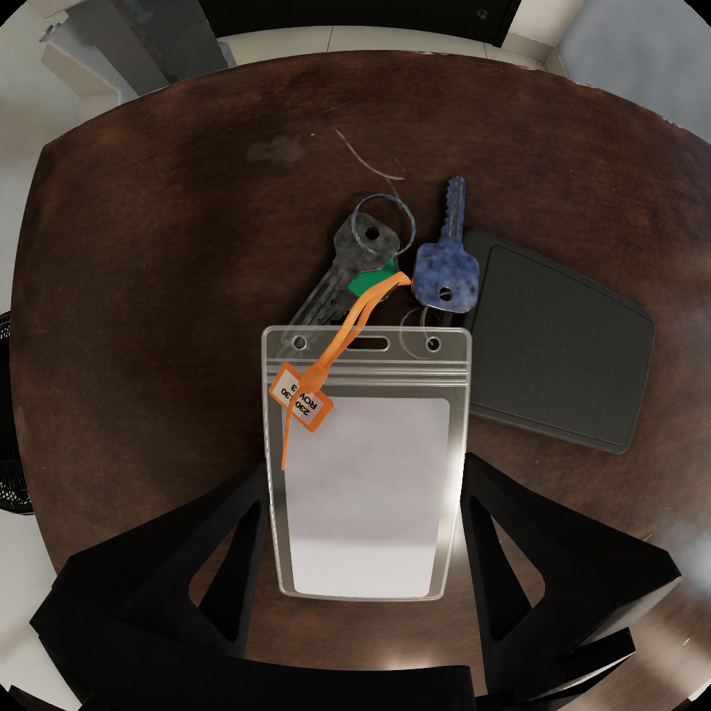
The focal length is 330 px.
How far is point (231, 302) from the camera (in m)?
0.117
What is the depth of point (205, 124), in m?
0.117
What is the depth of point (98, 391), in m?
0.118
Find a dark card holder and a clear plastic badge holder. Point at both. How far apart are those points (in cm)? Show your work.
Dark card holder: pixel (556, 341), depth ~ 10.8 cm
Clear plastic badge holder: pixel (334, 476), depth ~ 10.6 cm
Difference across the image ~ 9.3 cm
Depth difference = 10.8 - 10.6 = 0.2 cm
Total distance = sqrt(difference across the image**2 + depth difference**2) = sqrt(9.3**2 + 0.2**2) = 9.3 cm
